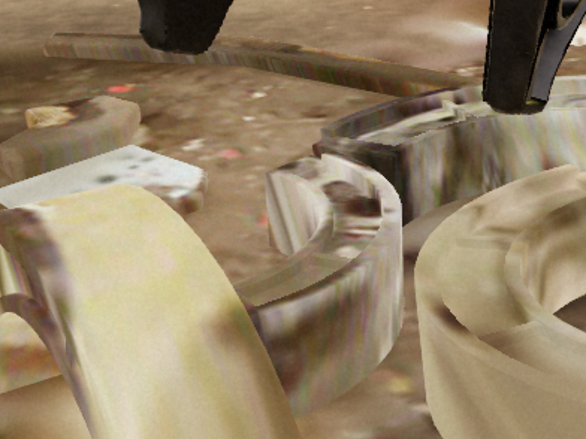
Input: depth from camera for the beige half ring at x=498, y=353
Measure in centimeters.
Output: 17.6 centimeters
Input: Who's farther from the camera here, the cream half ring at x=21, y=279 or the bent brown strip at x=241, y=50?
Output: the bent brown strip
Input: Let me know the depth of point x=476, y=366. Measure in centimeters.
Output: 17.6 centimeters
